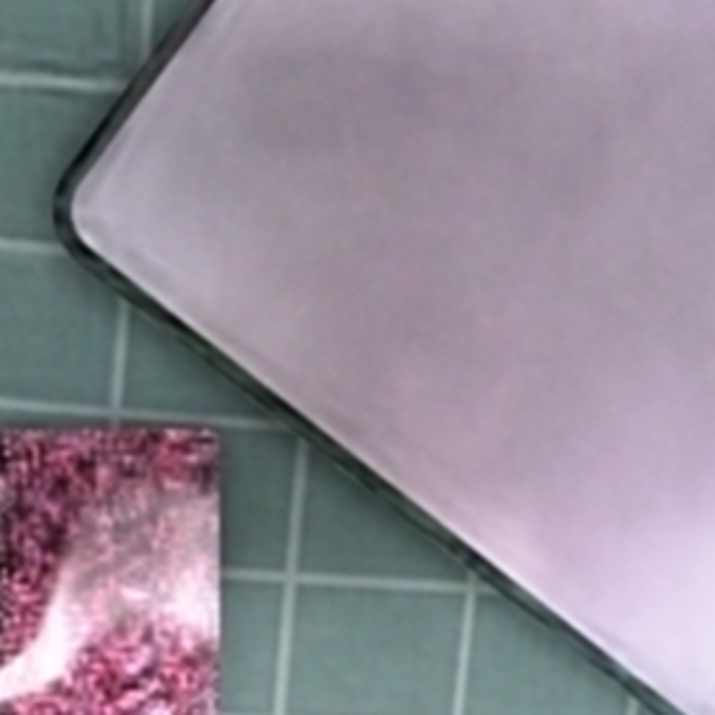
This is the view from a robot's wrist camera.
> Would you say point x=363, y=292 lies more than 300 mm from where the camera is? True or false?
false
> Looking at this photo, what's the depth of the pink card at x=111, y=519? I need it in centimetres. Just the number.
21.6
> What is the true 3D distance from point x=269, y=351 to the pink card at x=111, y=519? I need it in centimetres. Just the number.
5.7
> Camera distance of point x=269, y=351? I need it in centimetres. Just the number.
22.5
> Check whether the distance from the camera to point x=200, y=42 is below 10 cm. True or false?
false
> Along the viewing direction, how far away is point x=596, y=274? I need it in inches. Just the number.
9.6
